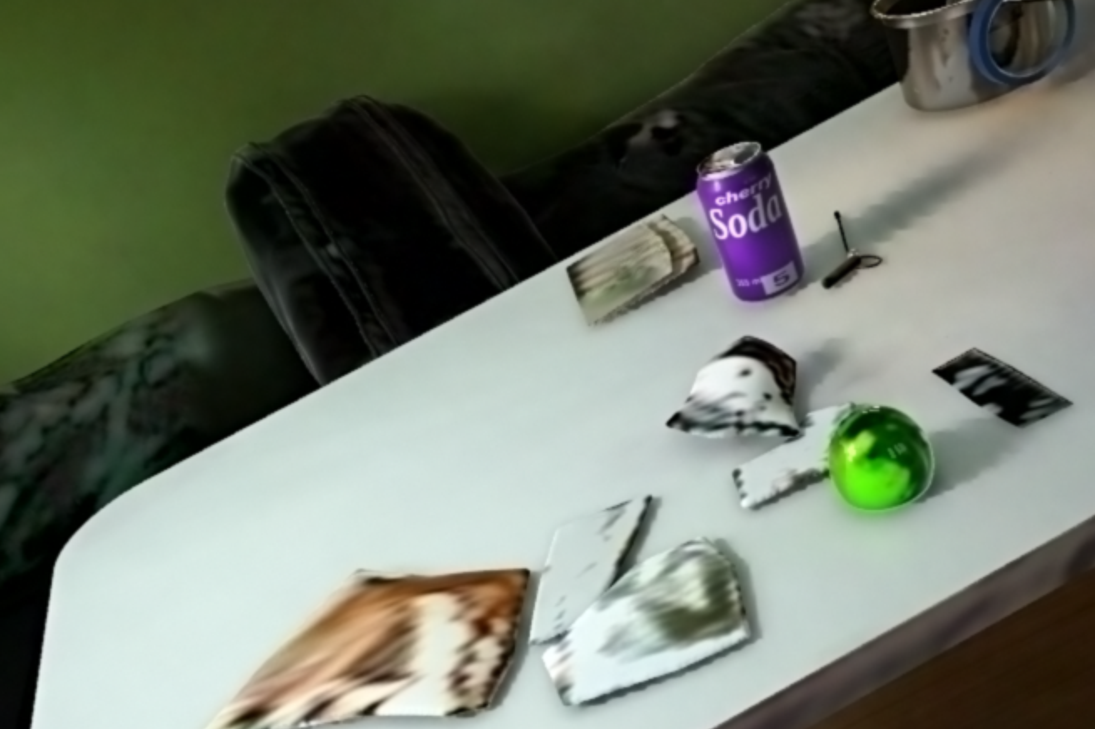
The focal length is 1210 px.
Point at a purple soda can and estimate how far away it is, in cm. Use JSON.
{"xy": [736, 193], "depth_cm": 98.6}
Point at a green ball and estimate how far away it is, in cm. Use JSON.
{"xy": [896, 450], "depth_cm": 73.3}
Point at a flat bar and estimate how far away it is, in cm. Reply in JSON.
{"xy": [980, 383], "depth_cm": 81.7}
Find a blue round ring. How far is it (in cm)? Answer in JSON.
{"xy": [1060, 10], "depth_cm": 111.7}
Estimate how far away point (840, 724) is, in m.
1.637
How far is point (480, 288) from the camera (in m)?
1.432
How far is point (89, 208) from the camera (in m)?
1.738
